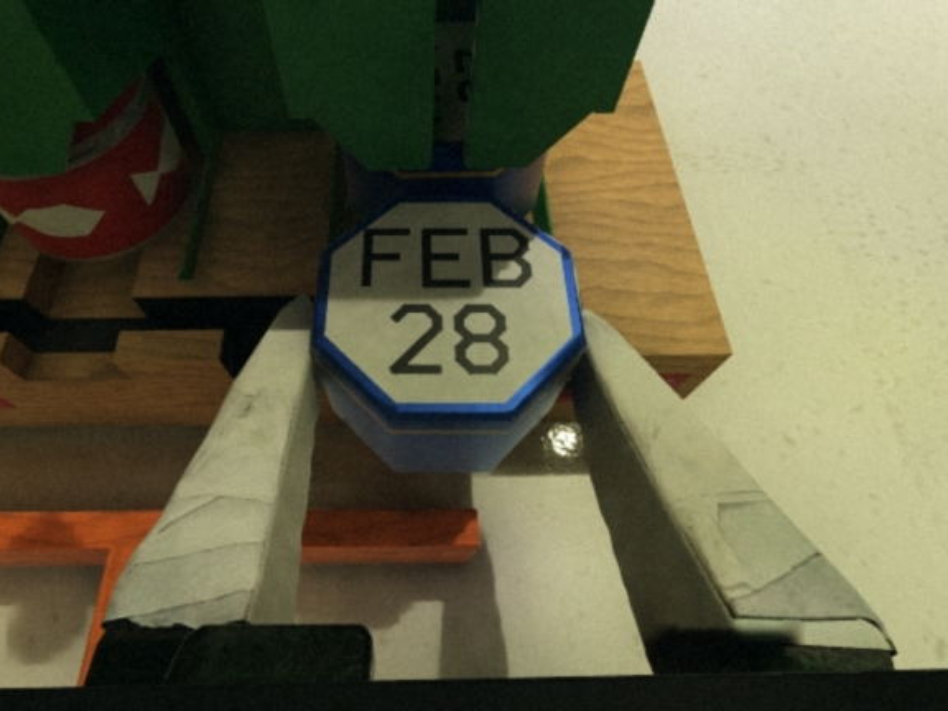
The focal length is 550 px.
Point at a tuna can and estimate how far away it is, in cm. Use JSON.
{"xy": [86, 218], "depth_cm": 14.7}
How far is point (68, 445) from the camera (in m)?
0.189
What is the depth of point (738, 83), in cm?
27.1
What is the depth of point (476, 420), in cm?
9.9
